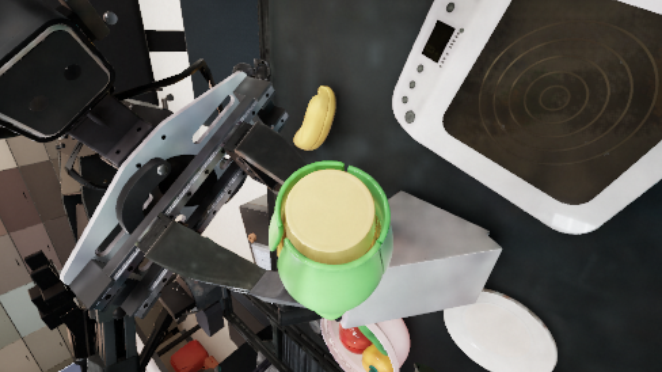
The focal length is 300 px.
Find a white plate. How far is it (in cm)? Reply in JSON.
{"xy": [521, 341], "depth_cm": 29.4}
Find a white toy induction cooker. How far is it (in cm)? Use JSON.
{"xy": [612, 68], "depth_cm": 17.5}
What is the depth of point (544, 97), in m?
0.200
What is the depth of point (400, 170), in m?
0.329
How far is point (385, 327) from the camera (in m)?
0.370
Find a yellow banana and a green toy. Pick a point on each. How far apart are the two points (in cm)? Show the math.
Yellow banana: at (315, 137), depth ≈ 36.0 cm
Green toy: at (315, 292), depth ≈ 9.0 cm
Offset across the image ≈ 7.8 cm
Depth offset = 36.0 - 9.0 = 27.0 cm
Distance = √(offset across the image² + depth offset²) = √(7.8² + 27.0²) = 28.1 cm
